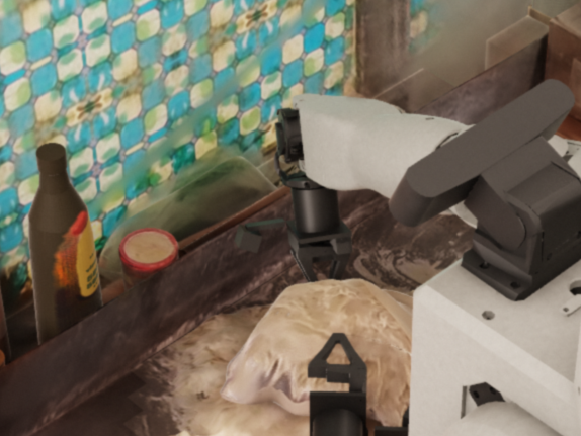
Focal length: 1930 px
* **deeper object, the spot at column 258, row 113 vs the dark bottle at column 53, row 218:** spot at column 258, row 113
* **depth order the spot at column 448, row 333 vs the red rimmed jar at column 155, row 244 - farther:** red rimmed jar at column 155, row 244
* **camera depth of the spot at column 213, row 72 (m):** 2.52
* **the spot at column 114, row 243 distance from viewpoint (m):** 2.51
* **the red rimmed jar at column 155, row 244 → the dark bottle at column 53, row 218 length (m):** 0.22
